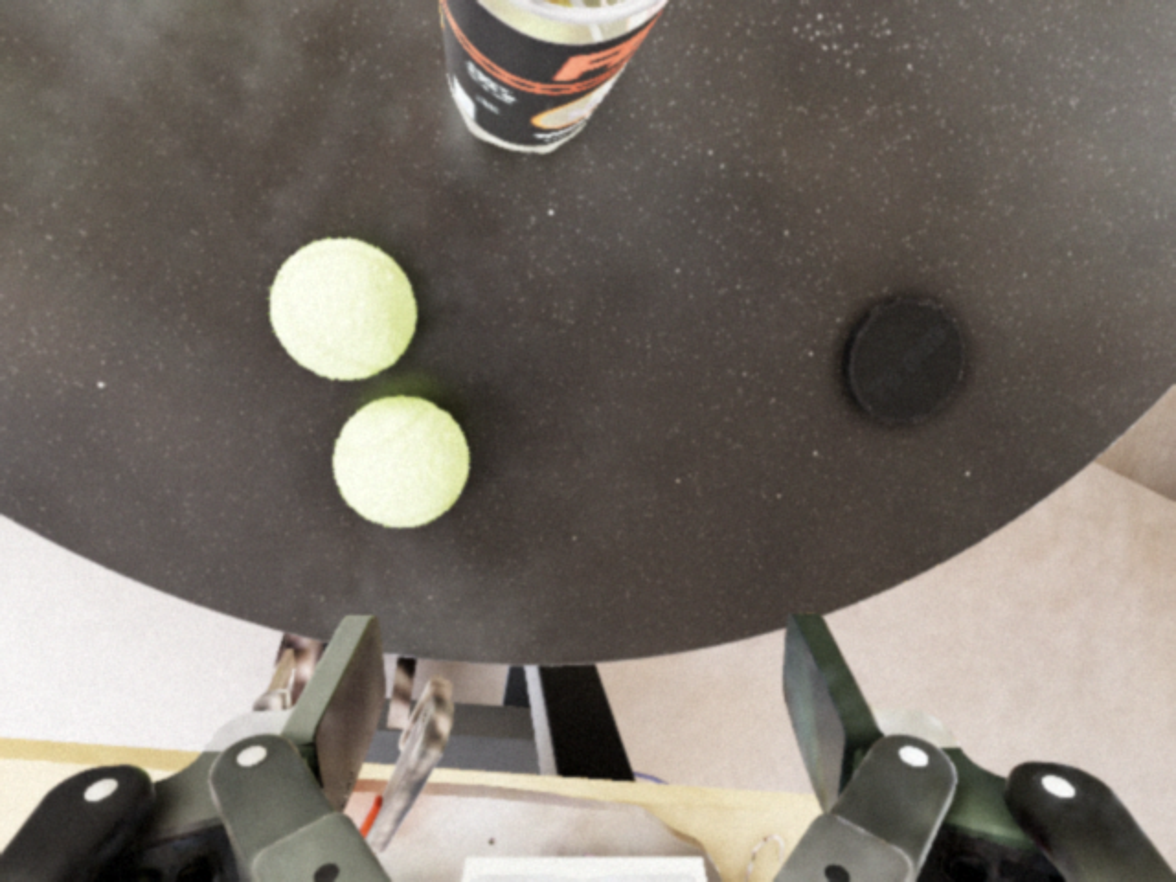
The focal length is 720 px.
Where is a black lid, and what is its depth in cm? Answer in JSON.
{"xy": [904, 368], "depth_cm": 44.1}
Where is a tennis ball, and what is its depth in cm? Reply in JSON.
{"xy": [373, 311], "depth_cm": 33.1}
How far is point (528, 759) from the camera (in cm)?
109.5
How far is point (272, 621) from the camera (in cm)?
41.8
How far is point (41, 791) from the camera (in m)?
0.445
